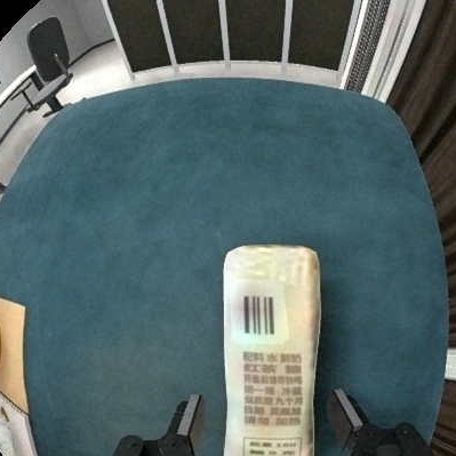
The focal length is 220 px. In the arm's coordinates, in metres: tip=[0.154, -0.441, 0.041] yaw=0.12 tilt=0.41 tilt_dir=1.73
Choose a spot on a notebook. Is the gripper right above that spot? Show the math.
Notebook: at (7, 318)
Spot straight below the gripper: (264, 391)
Error right in the image ≈ -0.331 m
Error up in the image ≈ 0.020 m
Image right, in the arm's axes = (cos(yaw), sin(yaw)) = (cos(0.12), sin(0.12)) = (0.993, 0.120)
Image up, in the arm's axes = (-sin(yaw), cos(yaw)) = (-0.120, 0.993)
Move = error right · image right + error up · image up = -0.331 · (0.993, 0.120) + 0.020 · (-0.120, 0.993) = (-0.331, -0.020) m
Goal = tip + move = (0.154, -0.441) + (-0.331, -0.020) = (-0.177, -0.461) m
Length of the move = √((-0.331)² + (-0.020)²) = 0.332 m
Lined up (within 0.02 m)? 0.332 ≥ 0.02, so no
